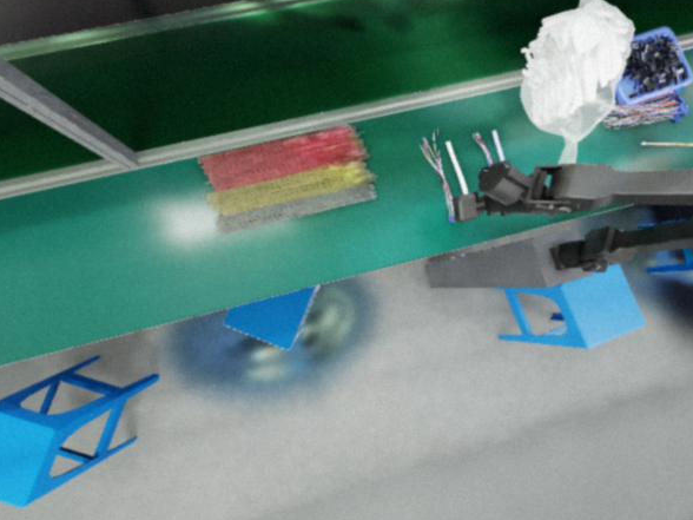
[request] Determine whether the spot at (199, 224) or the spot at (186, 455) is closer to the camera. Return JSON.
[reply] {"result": "spot at (199, 224)"}
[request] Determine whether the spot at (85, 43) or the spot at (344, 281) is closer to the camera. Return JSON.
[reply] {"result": "spot at (85, 43)"}
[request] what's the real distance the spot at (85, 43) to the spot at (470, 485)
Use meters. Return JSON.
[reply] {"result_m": 2.40}
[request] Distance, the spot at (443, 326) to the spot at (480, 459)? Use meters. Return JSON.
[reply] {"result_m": 0.74}
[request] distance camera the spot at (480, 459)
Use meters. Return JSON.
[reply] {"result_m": 1.34}
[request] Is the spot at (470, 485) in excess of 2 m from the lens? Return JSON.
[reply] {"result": false}
